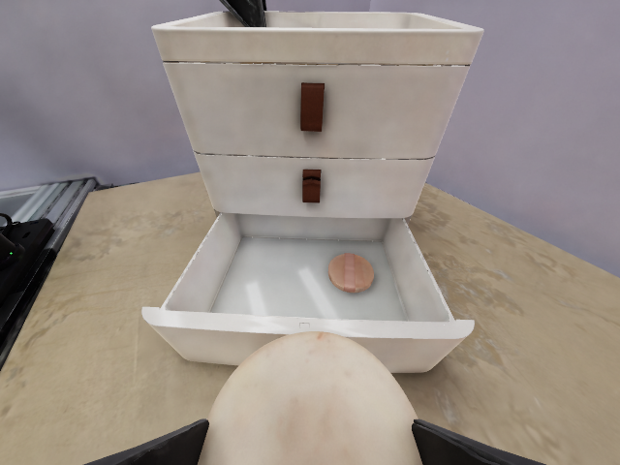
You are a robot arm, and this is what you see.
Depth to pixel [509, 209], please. 410 millimeters.
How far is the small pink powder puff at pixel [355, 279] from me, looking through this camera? 268 millimeters.
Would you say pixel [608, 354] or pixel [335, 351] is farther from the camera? Pixel [608, 354].
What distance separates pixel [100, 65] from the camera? 413 millimeters.
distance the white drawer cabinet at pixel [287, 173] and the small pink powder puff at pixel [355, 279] 153 millimeters.
